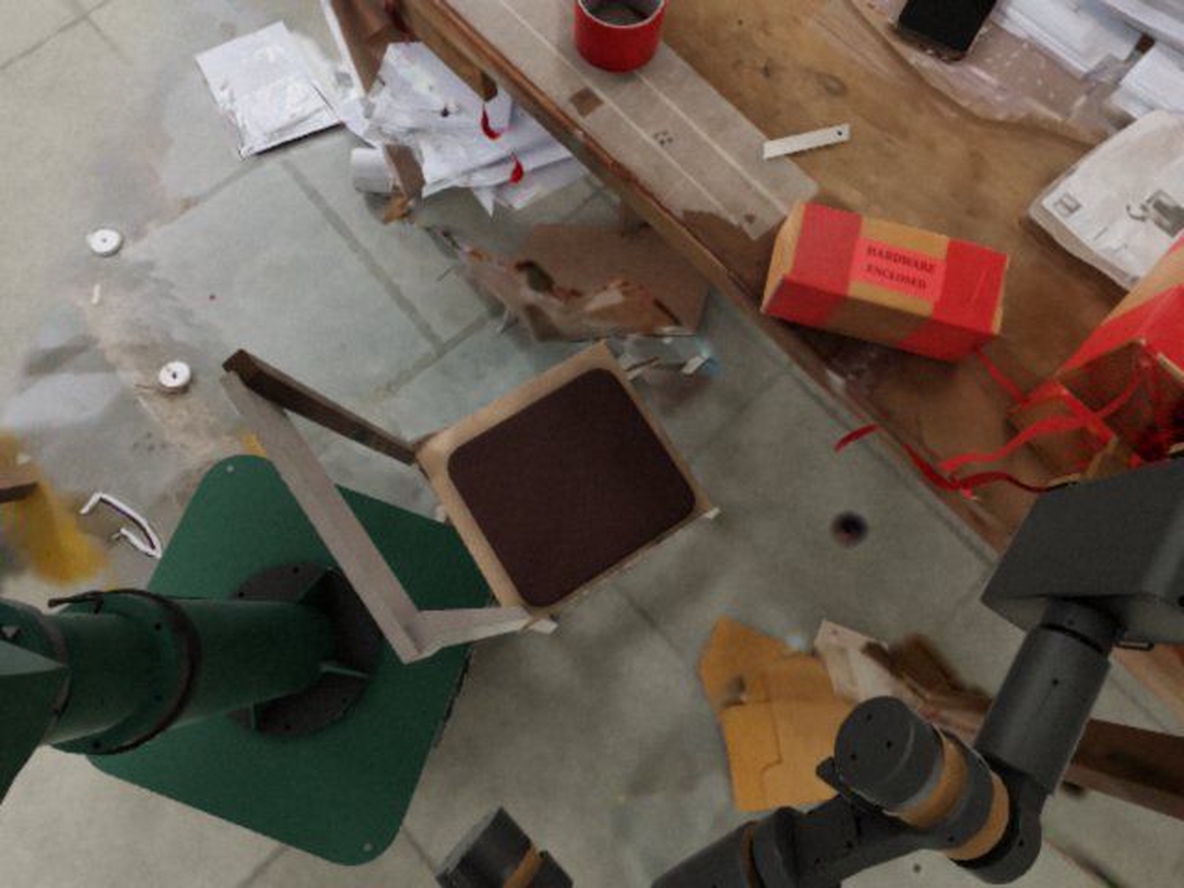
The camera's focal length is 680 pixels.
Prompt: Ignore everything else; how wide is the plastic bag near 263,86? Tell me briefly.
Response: That'd be about 0.216 m.

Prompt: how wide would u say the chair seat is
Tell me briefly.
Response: My estimate is 0.259 m.

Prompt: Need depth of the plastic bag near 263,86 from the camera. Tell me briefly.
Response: Roughly 1.527 m from the viewpoint.

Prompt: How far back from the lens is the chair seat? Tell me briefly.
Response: I'd say 0.884 m.

